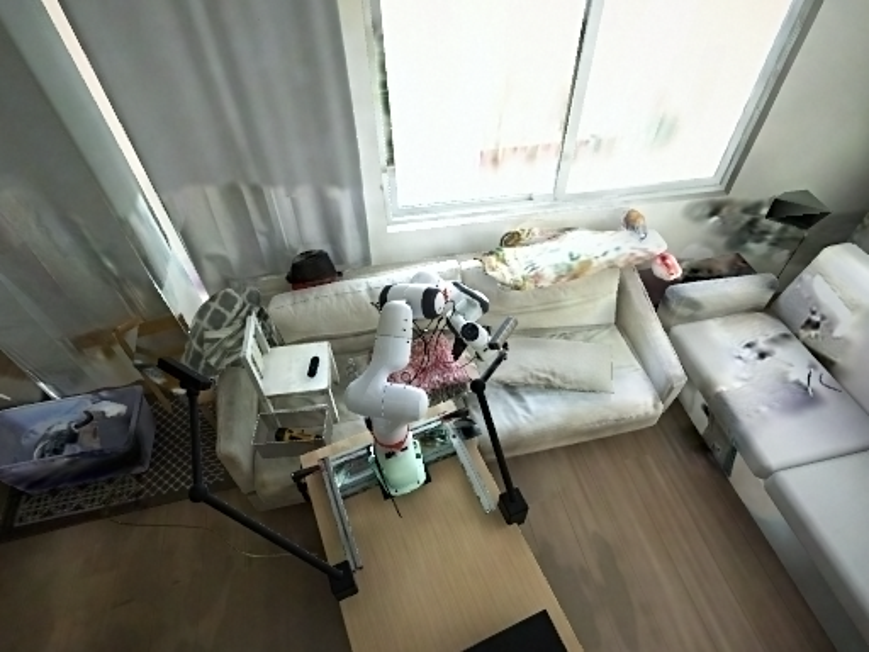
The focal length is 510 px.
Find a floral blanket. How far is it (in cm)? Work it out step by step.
Location: (583, 252)
Edge pixels: (482, 263), (666, 246)
Apparent size = sqrt((666 - 482)**2 + (263 - 246)**2) = 185 px
True size ~ 95.3 cm
Distance = focal length * true size / apparent size = 510 * 95.3 / 185 = 262.7 cm
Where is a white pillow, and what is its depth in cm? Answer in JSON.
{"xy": [550, 360], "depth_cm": 238.4}
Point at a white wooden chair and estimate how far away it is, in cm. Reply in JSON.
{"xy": [279, 370], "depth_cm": 220.2}
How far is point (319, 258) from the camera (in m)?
2.40
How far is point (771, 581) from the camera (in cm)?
222.4
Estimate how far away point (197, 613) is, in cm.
218.9
